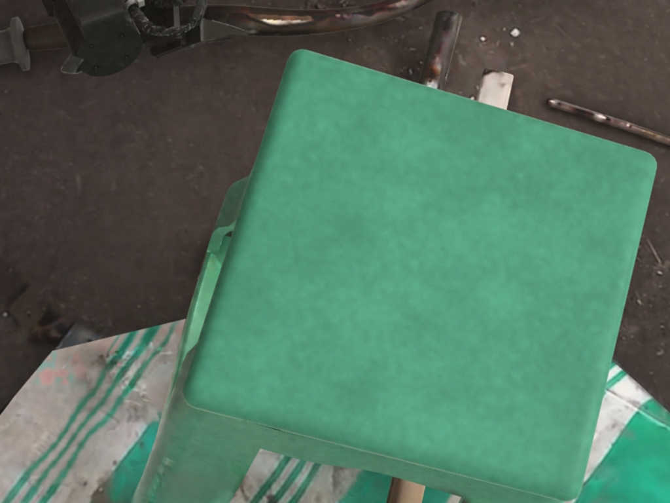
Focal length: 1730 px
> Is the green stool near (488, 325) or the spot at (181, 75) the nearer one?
The green stool near (488, 325).
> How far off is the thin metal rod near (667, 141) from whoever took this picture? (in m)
1.64 m.
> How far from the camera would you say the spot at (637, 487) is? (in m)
1.52 m.
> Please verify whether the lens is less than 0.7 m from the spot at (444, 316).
No.
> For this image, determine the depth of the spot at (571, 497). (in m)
1.06 m.
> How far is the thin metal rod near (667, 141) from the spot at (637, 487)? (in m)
0.34 m.
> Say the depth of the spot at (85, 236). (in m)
1.55 m.
